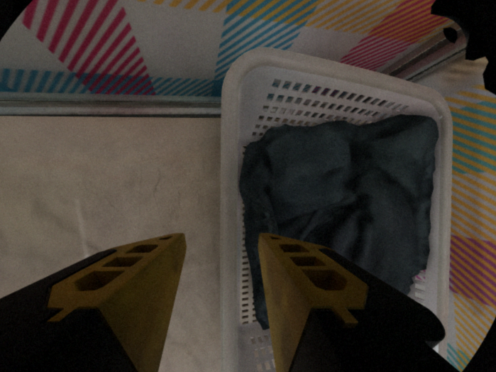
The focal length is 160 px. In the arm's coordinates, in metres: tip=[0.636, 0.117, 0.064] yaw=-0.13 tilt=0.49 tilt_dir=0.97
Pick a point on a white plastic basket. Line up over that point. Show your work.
White plastic basket: at (266, 67)
Spot straight below the gripper: (206, 216)
Error right in the picture ~ 0.040 m
Error up in the picture ~ 0.133 m
Picture right, in the arm's axes = (cos(yaw), sin(yaw)) = (cos(-0.13), sin(-0.13)) = (0.992, -0.130)
Picture up, in the arm's axes = (-sin(yaw), cos(yaw)) = (0.130, 0.992)
Move = error right * picture right + error up * picture up = 0.040 * (0.992, -0.130) + 0.133 * (0.130, 0.992) = (0.057, 0.127) m
Goal = tip + move = (0.636, 0.117) + (0.057, 0.127) = (0.693, 0.244) m
Distance to move = sqrt(0.057**2 + 0.127**2) = 0.139 m
Lined up to begin with (within 0.02 m)? 0.139 >= 0.02, so no
